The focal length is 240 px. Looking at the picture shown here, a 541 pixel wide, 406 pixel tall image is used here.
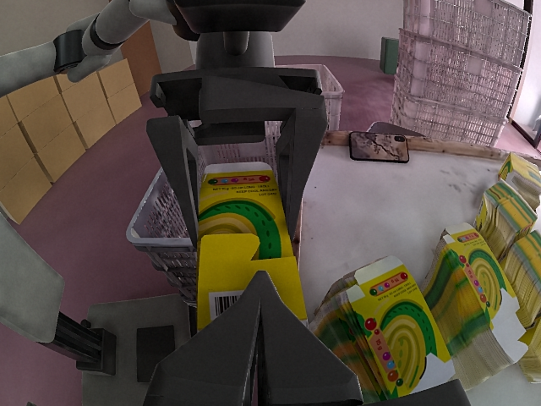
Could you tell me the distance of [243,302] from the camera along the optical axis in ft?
0.24

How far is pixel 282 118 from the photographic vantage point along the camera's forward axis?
138 mm

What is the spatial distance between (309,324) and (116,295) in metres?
1.14

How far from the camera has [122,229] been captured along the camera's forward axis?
4.316 feet

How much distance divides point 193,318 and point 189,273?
1.296ft

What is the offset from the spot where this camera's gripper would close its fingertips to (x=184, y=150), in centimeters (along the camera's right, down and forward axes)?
(-4.3, -6.6, 1.1)

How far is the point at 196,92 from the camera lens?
0.13m

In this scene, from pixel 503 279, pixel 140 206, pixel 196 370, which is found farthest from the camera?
pixel 140 206

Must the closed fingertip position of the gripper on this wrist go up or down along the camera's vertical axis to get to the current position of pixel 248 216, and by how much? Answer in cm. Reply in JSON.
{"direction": "up", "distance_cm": 2.9}

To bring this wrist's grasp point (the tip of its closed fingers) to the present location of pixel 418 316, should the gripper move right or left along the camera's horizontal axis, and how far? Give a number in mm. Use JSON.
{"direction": "right", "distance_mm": 138}

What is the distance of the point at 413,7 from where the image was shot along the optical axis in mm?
715

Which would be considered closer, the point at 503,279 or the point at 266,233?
the point at 266,233

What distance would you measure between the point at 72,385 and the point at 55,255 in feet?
3.07

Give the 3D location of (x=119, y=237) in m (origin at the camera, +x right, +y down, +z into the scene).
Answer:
(-0.923, 0.209, 1.271)

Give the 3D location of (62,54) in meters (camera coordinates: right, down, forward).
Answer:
(-0.342, -0.243, 0.236)

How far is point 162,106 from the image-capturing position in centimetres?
13.1

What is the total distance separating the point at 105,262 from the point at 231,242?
140.9 centimetres

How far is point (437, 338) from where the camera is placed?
0.522ft

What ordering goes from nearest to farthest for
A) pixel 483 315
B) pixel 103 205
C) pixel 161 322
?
pixel 483 315, pixel 161 322, pixel 103 205

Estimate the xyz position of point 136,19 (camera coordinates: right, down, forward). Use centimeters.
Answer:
(-14.6, -20.0, 18.0)

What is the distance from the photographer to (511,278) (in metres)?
0.20

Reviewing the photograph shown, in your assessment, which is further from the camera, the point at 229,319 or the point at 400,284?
the point at 400,284

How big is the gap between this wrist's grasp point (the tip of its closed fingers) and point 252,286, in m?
0.03

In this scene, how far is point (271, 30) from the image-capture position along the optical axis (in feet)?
0.28

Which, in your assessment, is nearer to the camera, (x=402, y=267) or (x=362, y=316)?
(x=362, y=316)

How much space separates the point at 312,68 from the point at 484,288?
60.94 inches

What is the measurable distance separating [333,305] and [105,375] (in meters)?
0.87
